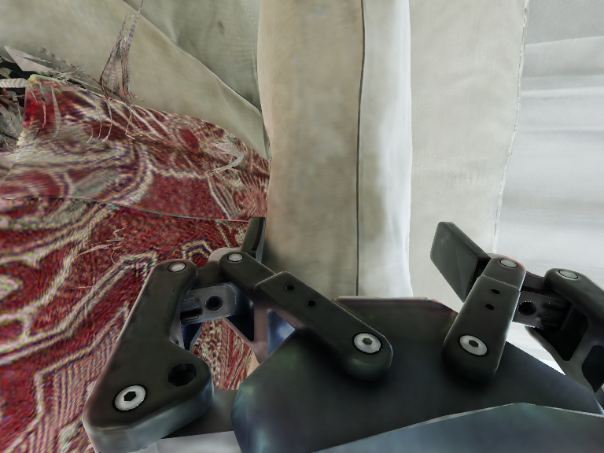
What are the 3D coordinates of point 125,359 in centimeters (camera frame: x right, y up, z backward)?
(-4.0, -3.0, -7.2)

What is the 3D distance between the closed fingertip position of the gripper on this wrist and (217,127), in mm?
100

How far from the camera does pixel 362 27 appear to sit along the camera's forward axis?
12.5cm

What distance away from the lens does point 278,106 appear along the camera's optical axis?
13.5 centimetres

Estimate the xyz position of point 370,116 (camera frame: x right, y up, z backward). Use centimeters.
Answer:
(2.8, 4.5, -13.2)

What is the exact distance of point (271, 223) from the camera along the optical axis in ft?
0.434

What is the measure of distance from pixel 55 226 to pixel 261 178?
18.0 centimetres

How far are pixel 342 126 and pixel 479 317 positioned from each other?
8.3cm

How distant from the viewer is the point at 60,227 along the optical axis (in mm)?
101

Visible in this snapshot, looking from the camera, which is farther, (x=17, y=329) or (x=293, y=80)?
(x=293, y=80)

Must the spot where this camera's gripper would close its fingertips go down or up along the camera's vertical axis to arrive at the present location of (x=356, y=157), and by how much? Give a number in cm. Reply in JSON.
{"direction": "up", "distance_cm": 2.6}

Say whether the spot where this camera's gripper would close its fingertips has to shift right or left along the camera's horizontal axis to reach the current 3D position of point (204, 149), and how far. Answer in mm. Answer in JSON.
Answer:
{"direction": "left", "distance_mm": 76}

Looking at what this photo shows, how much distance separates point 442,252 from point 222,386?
0.578 ft

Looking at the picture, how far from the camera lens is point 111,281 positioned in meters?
0.124

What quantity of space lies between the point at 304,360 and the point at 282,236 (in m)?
0.059

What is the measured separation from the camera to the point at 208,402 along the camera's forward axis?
70mm

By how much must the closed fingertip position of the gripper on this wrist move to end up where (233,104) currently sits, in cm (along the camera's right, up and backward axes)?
(-8.4, 10.7, -11.3)

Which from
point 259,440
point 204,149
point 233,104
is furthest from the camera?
point 233,104

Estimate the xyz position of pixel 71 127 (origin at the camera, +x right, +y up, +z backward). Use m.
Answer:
(-0.076, 0.032, -0.105)

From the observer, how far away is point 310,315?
8.1 cm

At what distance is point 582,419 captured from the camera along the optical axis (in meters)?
0.039

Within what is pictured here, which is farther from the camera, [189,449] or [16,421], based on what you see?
[16,421]

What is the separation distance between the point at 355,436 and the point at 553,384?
50 millimetres

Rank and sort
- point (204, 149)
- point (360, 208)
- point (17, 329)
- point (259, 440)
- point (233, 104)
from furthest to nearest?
1. point (233, 104)
2. point (204, 149)
3. point (360, 208)
4. point (17, 329)
5. point (259, 440)

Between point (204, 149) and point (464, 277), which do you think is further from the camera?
point (204, 149)

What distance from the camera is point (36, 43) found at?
11.4 centimetres
